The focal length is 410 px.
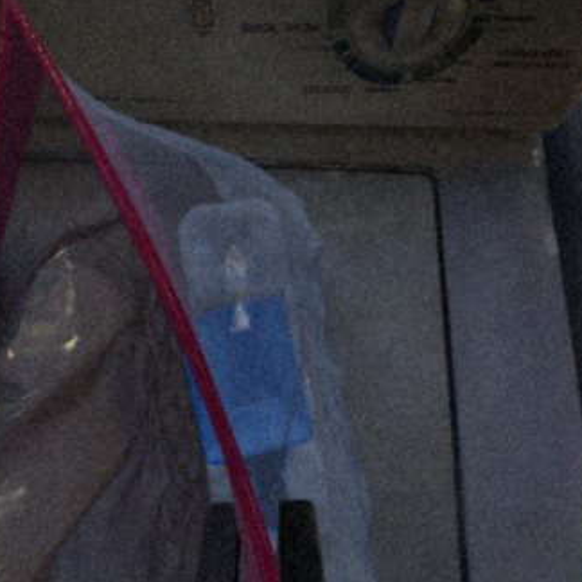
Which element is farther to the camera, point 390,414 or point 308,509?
point 390,414

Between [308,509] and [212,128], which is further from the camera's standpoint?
[212,128]

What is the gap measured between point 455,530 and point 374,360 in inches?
4.28

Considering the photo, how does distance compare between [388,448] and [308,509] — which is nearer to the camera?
[308,509]

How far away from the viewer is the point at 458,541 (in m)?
0.305

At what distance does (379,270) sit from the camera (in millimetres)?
305

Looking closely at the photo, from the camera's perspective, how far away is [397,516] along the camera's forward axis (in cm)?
30.0

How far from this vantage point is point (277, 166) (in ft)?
1.045

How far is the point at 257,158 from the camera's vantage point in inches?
12.08

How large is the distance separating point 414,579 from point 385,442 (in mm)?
74

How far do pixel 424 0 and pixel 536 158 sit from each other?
17.4 centimetres

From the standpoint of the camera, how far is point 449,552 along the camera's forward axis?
0.303 meters

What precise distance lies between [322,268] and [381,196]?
72 millimetres

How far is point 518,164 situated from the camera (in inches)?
12.08

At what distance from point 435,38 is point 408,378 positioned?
218 mm

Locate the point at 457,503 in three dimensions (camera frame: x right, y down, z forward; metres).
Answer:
(0.103, 0.125, 0.305)

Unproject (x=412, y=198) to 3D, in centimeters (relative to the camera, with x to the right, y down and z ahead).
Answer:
(9.2, -7.4, 30.9)

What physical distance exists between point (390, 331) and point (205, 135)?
0.200 metres

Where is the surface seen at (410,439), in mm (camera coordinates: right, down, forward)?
(76, 88, 302)

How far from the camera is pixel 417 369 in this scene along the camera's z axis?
0.304 meters

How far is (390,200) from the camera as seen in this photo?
0.308m
